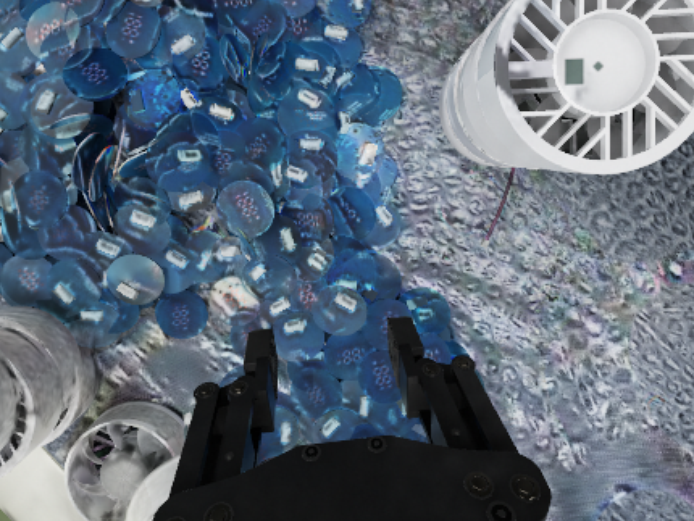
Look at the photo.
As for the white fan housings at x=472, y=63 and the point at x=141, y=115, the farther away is the point at x=141, y=115.
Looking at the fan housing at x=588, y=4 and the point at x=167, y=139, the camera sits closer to the fan housing at x=588, y=4.
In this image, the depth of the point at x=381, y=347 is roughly 31.1 cm.
